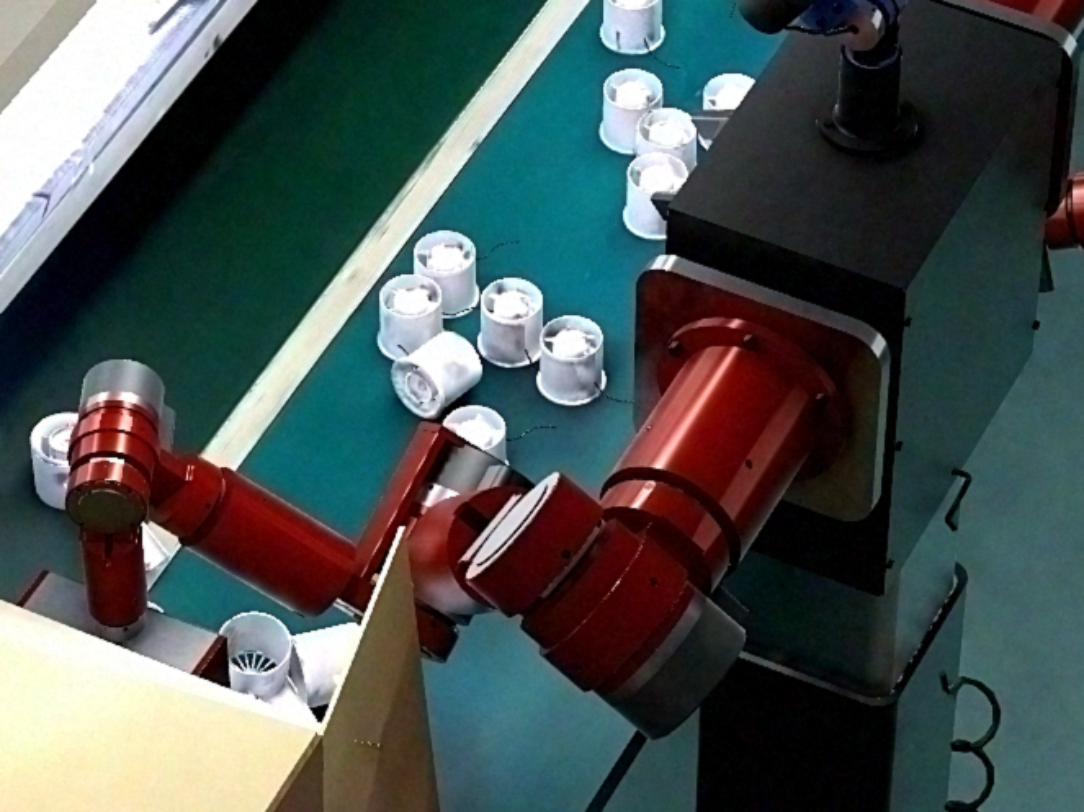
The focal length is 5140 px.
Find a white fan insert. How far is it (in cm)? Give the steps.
Position in the image: (577, 373)
Edges: (571, 315), (571, 404)
Apparent size = 404 - 315 = 89 px
Real size: about 7.3 cm
Distance from the camera = focal length * real size / apparent size = 5140 * 7.3 / 89 = 421.6 cm
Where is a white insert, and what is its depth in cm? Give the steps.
Position in the image: (640, 28)
Edges: (600, 31), (662, 17)
Apparent size = sqrt((662 - 600)^2 + (31 - 17)^2) = 64 px
Real size: about 5.8 cm
Distance from the camera = focal length * real size / apparent size = 5140 * 5.8 / 64 = 465.8 cm
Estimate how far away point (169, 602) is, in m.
4.045
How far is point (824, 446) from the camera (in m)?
3.587
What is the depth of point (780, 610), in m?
3.910
